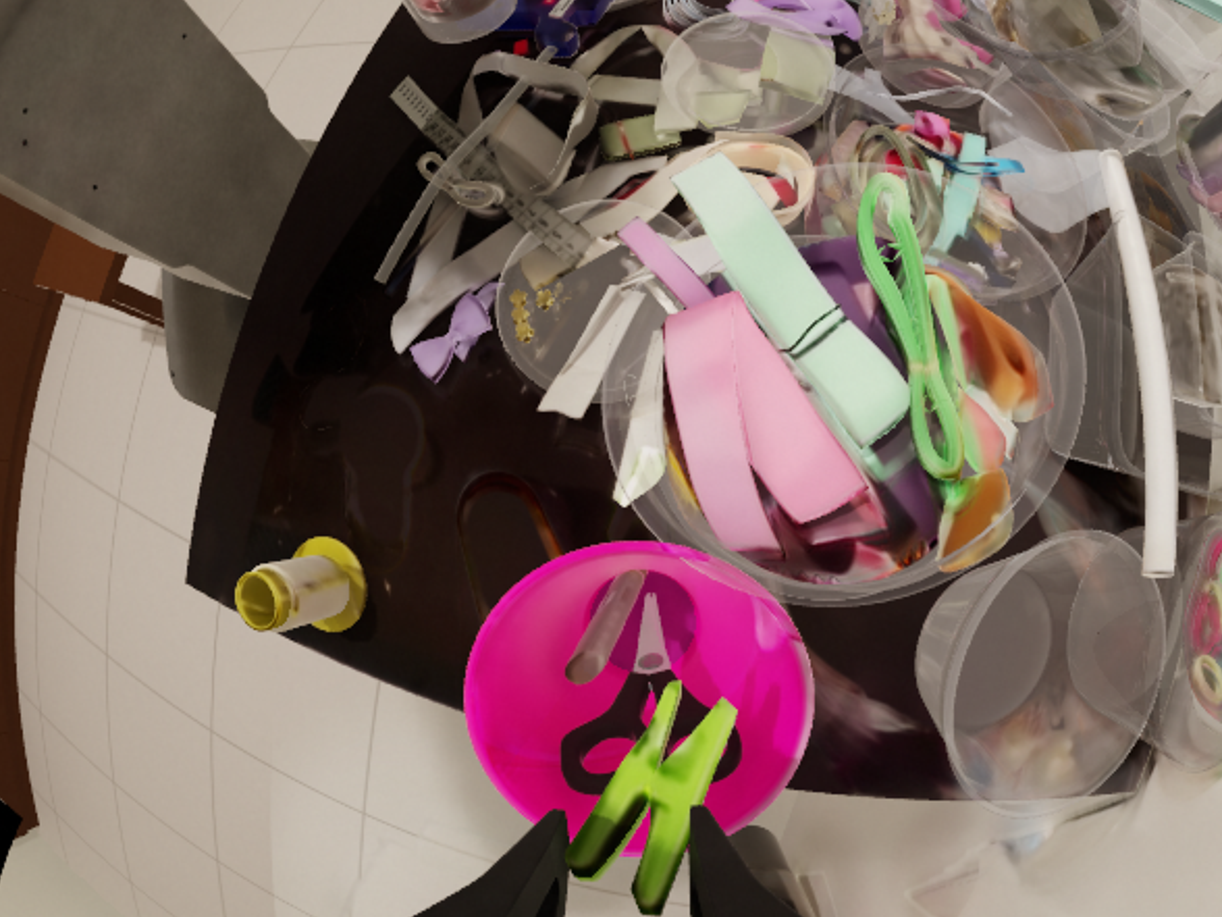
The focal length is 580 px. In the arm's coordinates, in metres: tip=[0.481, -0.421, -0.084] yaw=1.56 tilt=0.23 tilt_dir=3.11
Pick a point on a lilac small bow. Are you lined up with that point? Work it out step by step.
Lilac small bow: pixel (474, 321)
Where the gripper would land: (630, 806)
Error right in the image ≈ -0.096 m
Error up in the image ≈ 0.164 m
Image right, in the arm's axes = (cos(yaw), sin(yaw)) = (cos(1.56), sin(1.56)) = (0.011, 1.000)
Image up, in the arm's axes = (-sin(yaw), cos(yaw)) = (-1.000, 0.011)
Move = error right × image right + error up × image up = -0.096 × (0.011, 1.000) + 0.164 × (-1.000, 0.011) = (-0.165, -0.094) m
New position = tip + move = (0.481, -0.421) + (-0.165, -0.094) = (0.316, -0.515) m
Distance to move = √((-0.165)² + (-0.094)²) = 0.190 m
Lined up (within 0.02 m)? 0.190 ≥ 0.02, so no
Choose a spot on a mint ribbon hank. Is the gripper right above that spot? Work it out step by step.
Mint ribbon hank: pixel (715, 190)
Where the gripper would land: (630, 806)
Error right in the image ≈ 0.027 m
Error up in the image ≈ 0.179 m
Image right, in the arm's axes = (cos(yaw), sin(yaw)) = (cos(1.56), sin(1.56)) = (0.011, 1.000)
Image up, in the arm's axes = (-sin(yaw), cos(yaw)) = (-1.000, 0.011)
Move = error right × image right + error up × image up = 0.027 × (0.011, 1.000) + 0.179 × (-1.000, 0.011) = (-0.179, 0.029) m
New position = tip + move = (0.481, -0.421) + (-0.179, 0.029) = (0.302, -0.392) m
Distance to move = √((-0.179)² + 0.029²) = 0.181 m
Lined up (within 0.02 m)? 0.181 ≥ 0.02, so no
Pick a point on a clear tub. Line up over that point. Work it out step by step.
Clear tub: pixel (1044, 712)
Where the gripper would land: (630, 806)
Error right in the image ≈ 0.239 m
Error up in the image ≈ -0.069 m, after correcting for the viewing angle (in raw pixels, the point is above the landing spot)
Image right, in the arm's axes = (cos(yaw), sin(yaw)) = (cos(1.56), sin(1.56)) = (0.011, 1.000)
Image up, in the arm's axes = (-sin(yaw), cos(yaw)) = (-1.000, 0.011)
Move = error right × image right + error up × image up = 0.239 × (0.011, 1.000) + (-0.069) × (-1.000, 0.011) = (0.072, 0.238) m
New position = tip + move = (0.481, -0.421) + (0.072, 0.238) = (0.553, -0.183) m
Distance to move = √(0.072² + 0.238²) = 0.249 m
Lined up before the move (within 0.02 m)? 0.249 ≥ 0.02, so no
